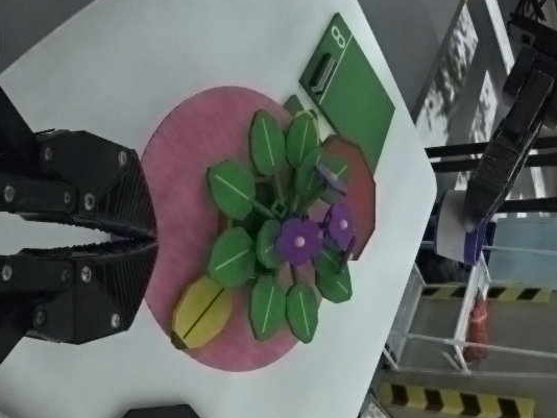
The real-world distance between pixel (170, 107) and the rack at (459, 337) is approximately 185.7 centimetres.
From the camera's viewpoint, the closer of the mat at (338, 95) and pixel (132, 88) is pixel (132, 88).
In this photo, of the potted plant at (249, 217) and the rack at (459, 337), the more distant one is the rack.
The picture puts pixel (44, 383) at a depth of 31.7 centimetres.
